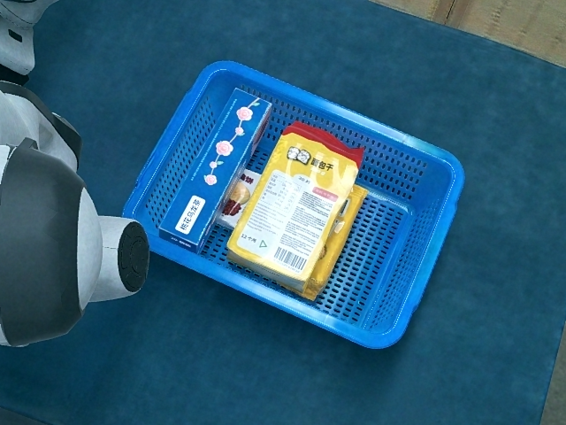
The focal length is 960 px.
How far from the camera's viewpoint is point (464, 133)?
129.7 cm

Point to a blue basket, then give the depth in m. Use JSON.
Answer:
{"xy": [443, 171], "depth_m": 1.165}

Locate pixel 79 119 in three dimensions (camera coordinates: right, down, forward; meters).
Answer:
(-0.267, -0.122, 1.259)

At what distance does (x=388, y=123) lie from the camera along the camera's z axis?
4.246ft

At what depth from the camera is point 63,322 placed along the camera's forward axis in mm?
499

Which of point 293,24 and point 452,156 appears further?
point 293,24

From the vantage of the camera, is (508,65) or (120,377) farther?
(508,65)

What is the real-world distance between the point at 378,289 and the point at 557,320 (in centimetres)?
22.7

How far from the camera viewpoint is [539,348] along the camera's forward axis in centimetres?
117.9

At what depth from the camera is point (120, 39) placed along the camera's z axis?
1.31 m

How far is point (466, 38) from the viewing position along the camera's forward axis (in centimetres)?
136.2

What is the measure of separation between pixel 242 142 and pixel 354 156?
0.14m

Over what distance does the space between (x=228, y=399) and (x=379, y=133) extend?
365mm

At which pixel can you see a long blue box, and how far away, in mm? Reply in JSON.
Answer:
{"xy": [224, 148], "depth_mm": 1150}

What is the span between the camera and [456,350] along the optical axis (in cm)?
117.0

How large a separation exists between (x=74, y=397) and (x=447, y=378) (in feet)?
1.44

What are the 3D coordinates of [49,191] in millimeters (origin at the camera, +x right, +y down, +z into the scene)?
(-118, -11, 486)

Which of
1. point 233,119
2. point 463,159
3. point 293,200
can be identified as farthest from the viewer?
point 463,159

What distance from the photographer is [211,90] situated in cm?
119.1
